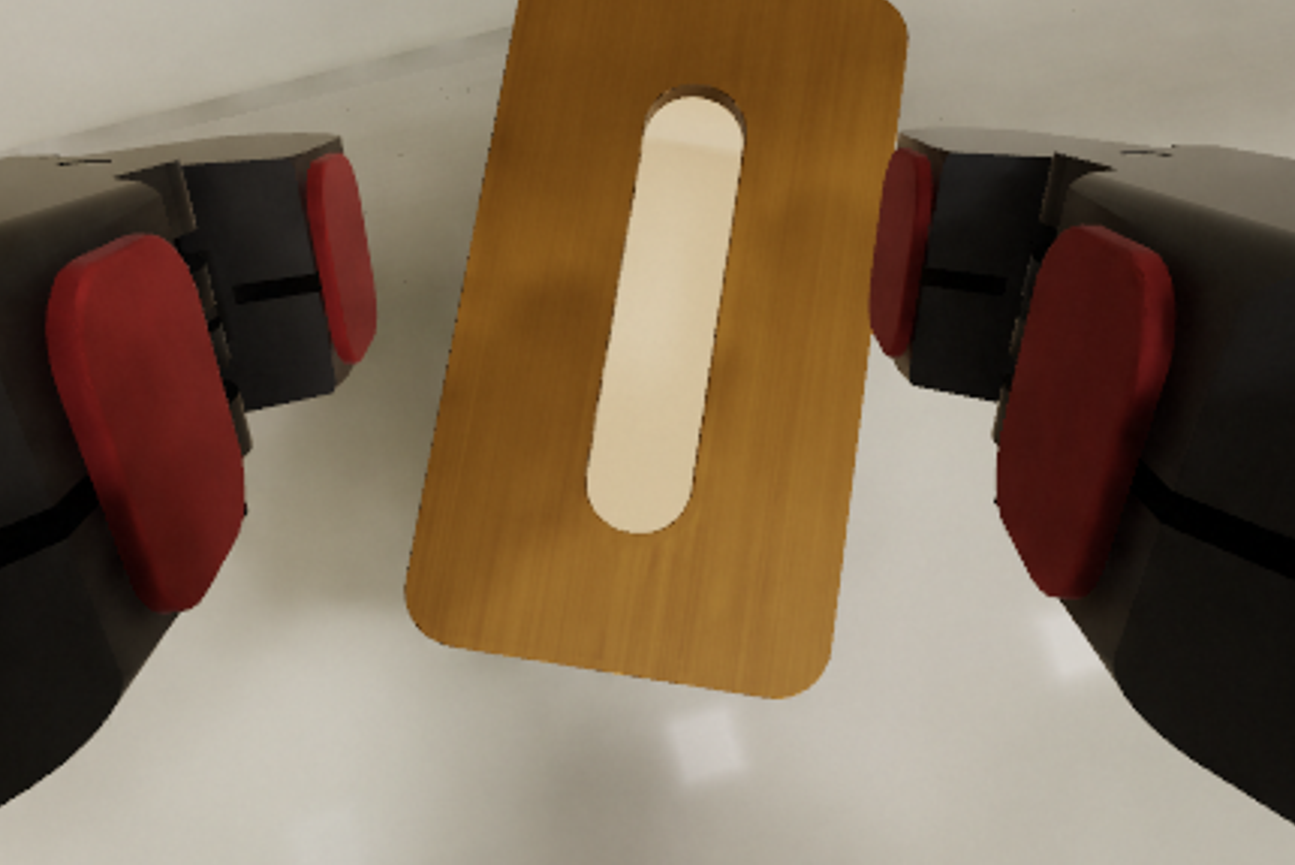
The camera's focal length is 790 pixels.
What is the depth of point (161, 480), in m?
0.073
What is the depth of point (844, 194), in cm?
24.3
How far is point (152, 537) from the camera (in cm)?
7.1
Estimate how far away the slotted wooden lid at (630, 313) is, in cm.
23.8
